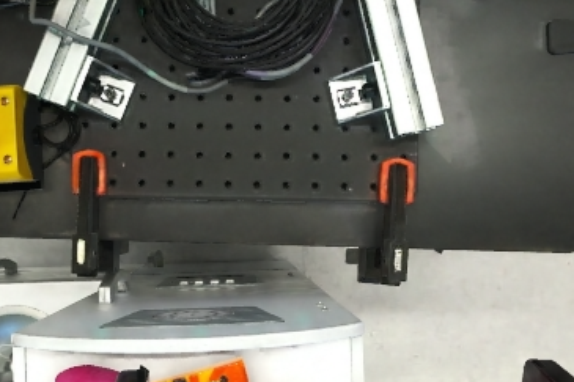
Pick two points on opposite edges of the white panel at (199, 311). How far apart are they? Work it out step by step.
Physical size ≈ 25.8 cm
Endpoints: (58, 311), (348, 311)
Apparent size = 348 − 58 = 290 px
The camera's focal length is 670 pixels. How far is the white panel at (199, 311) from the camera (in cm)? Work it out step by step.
Depth = focal length × physical size ÷ apparent size = 670 × 25.8 ÷ 290 = 59.6 cm
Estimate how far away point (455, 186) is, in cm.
59.3
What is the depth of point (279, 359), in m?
0.485
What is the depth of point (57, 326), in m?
0.508
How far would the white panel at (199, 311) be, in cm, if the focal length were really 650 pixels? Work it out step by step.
Depth = focal length × physical size ÷ apparent size = 650 × 25.8 ÷ 290 = 57.8 cm
